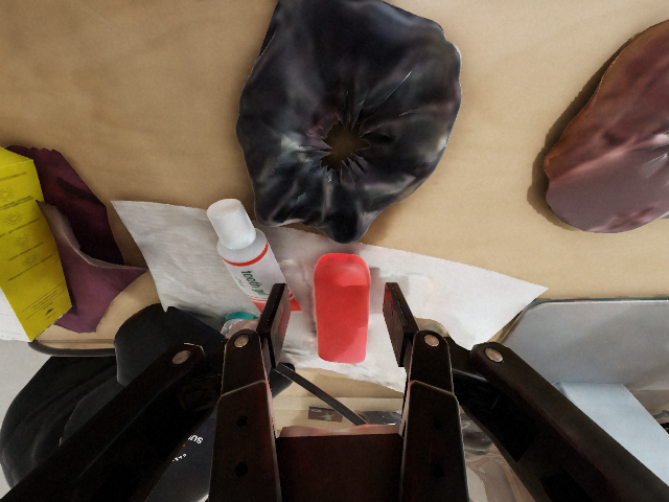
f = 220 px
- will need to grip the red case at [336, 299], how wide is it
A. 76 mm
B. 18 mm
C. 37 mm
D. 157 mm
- C.
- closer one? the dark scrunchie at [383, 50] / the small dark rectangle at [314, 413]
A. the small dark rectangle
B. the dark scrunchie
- B.
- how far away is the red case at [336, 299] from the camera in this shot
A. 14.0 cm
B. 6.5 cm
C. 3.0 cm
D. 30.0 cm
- A.
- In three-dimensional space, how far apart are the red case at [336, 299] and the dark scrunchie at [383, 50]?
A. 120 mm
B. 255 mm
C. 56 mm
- A.
